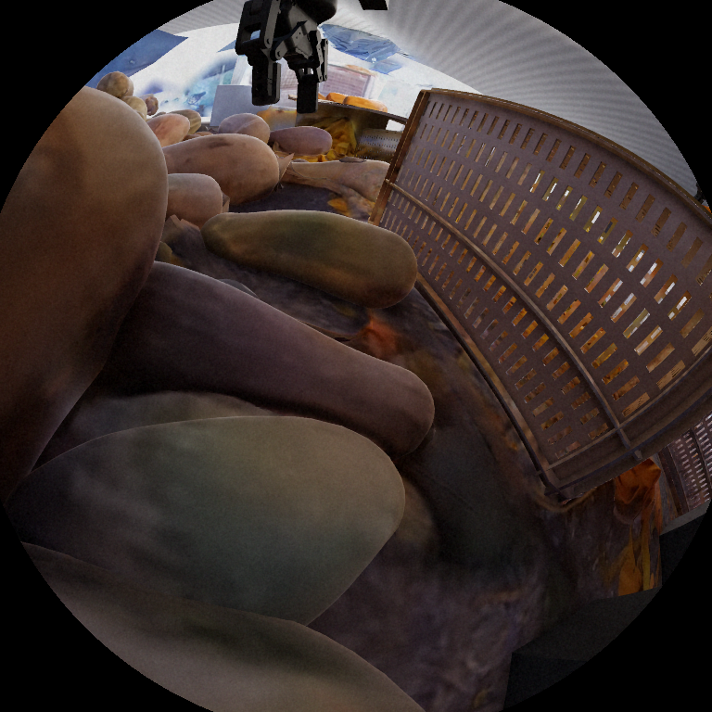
- Distance from camera to the tan squash at pixel (x=370, y=173) minus distance to the surface at (x=268, y=321): what is it?
- 31 cm
- Figure out the depth difference between the surface at (x=376, y=240) and the closer loose squash at pixel (x=268, y=359)
- 10 cm
- Which one is more in the foreground, the surface at (x=105, y=364) or the surface at (x=536, y=444)?
- The surface at (x=105, y=364)
- For my depth test, please say which of the surface at (x=270, y=484) and the surface at (x=206, y=321) is the farther object.
- The surface at (x=206, y=321)
- What is the distance between the camera and the surface at (x=170, y=430)?
- 7 cm
- How far is the loose squash at pixel (x=268, y=359) to the tan squash at pixel (x=370, y=173)?
- 50 cm
